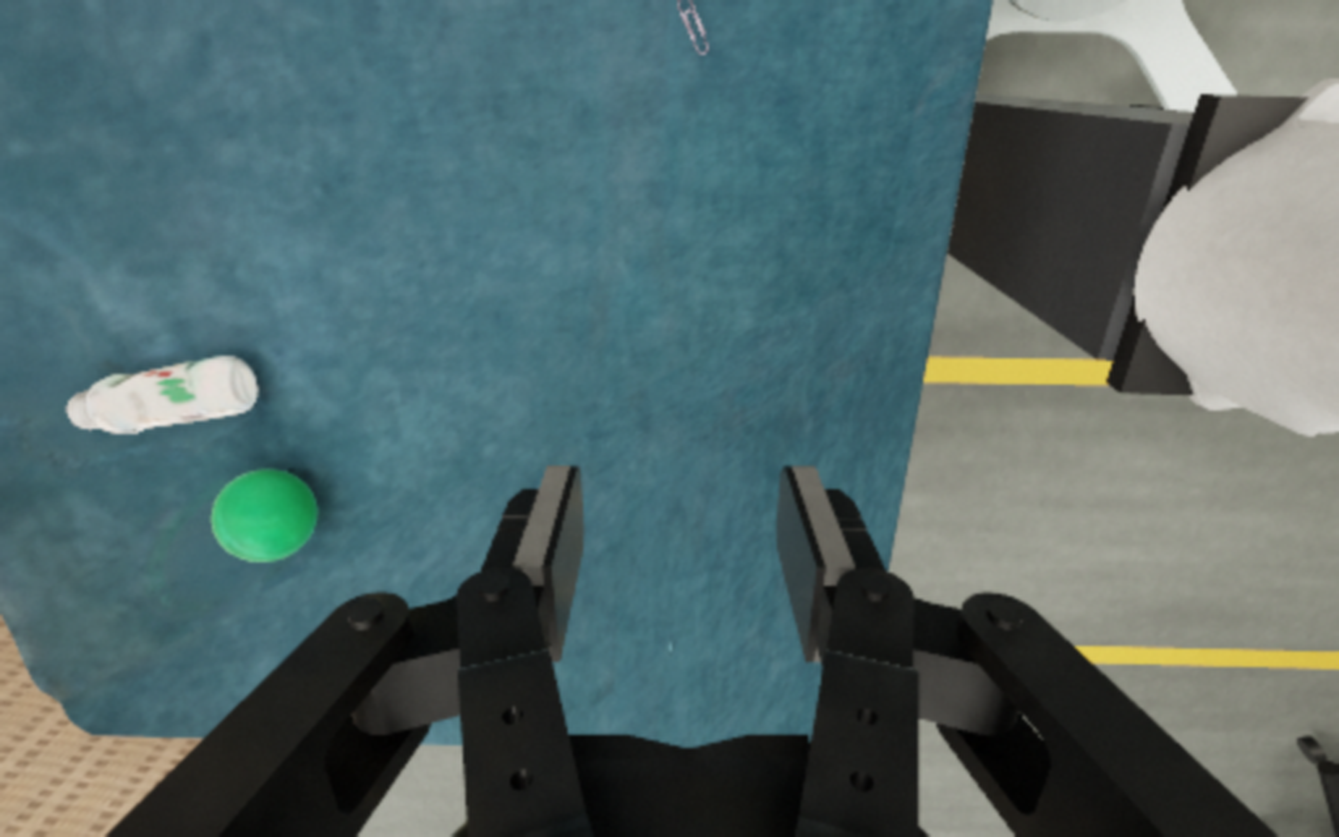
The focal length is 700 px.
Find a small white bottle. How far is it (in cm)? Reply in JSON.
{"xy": [205, 398], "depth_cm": 43.3}
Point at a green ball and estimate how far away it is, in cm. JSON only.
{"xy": [283, 524], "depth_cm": 46.0}
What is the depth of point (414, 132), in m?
0.398
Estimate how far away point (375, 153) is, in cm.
40.3
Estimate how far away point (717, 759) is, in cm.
8.7
